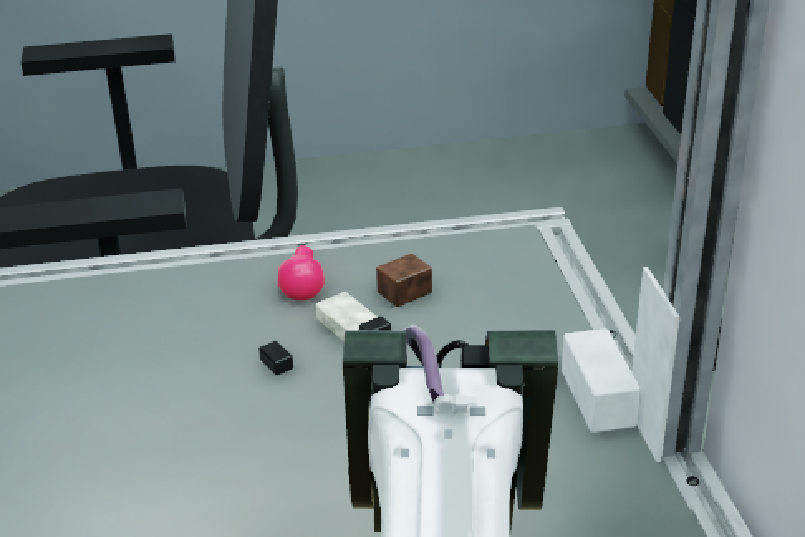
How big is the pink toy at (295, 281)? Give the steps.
Physical span ≈ 5.1 cm
Edge pixels: (283, 293), (318, 262)
Span in pixels = √((318 − 283)² + (293 − 262)²) = 47 px
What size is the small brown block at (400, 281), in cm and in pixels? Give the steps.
Physical span ≈ 6.5 cm
Edge pixels: (377, 290), (432, 269)
Span in pixels = √((432 − 377)² + (290 − 269)²) = 59 px
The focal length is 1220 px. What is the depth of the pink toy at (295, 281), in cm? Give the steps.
Depth = focal length × physical span / span in pixels = 1220 × 5.1 / 47 = 132.4 cm
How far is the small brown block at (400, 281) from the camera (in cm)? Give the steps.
Depth = focal length × physical span / span in pixels = 1220 × 6.5 / 59 = 134.4 cm
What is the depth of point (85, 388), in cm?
123.0
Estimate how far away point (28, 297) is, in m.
1.370
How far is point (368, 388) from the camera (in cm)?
51.7
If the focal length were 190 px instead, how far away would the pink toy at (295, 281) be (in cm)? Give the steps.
Depth = focal length × physical span / span in pixels = 190 × 5.1 / 47 = 20.6 cm
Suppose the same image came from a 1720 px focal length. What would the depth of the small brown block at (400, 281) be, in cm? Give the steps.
Depth = focal length × physical span / span in pixels = 1720 × 6.5 / 59 = 189.5 cm
